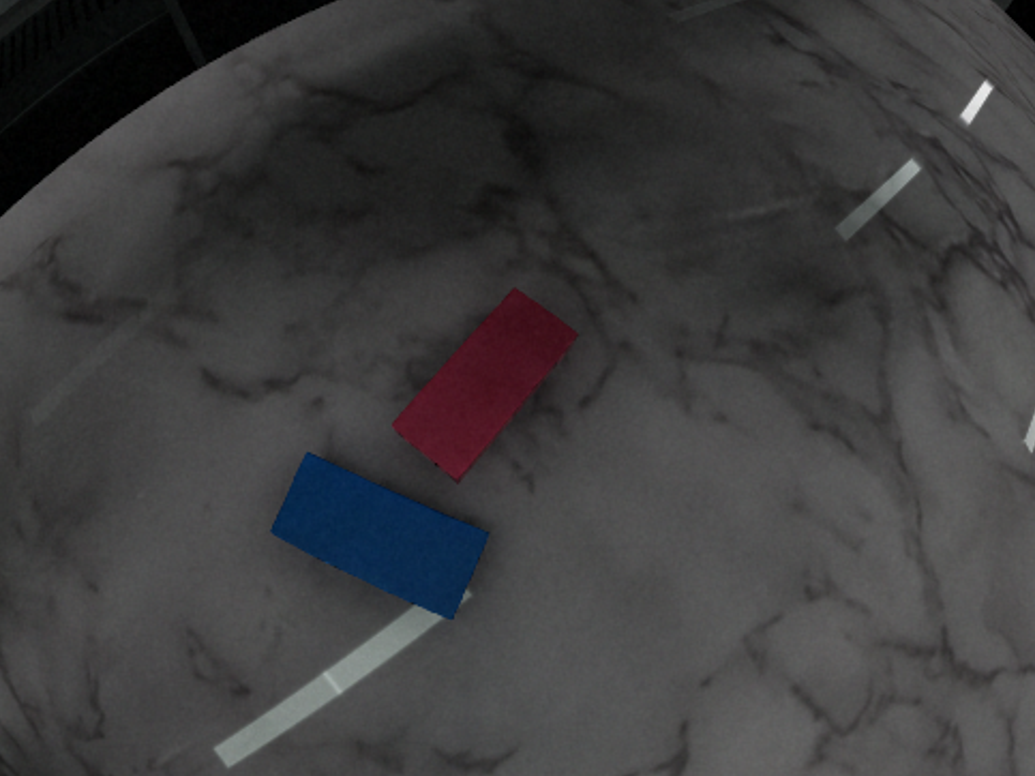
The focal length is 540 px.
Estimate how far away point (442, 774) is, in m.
0.10
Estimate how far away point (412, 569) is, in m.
0.10
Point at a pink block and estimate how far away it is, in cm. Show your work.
Position in the image: (470, 391)
Endpoints: (424, 454), (546, 309)
Size in the image = √((546 - 424)² + (454 - 309)²) = 189 px
Physical size ≈ 4.3 cm
Depth = focal length · physical size / size in the image = 540 · 4.3 / 189 = 12.3 cm
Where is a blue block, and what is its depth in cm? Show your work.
Position in the image: (416, 549)
Endpoints: (359, 578), (398, 493)
Size in the image = √((398 - 359)² + (578 - 493)²) = 94 px
Physical size ≈ 2.0 cm
Depth = focal length · physical size / size in the image = 540 · 2.0 / 94 = 11.5 cm
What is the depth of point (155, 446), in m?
0.12
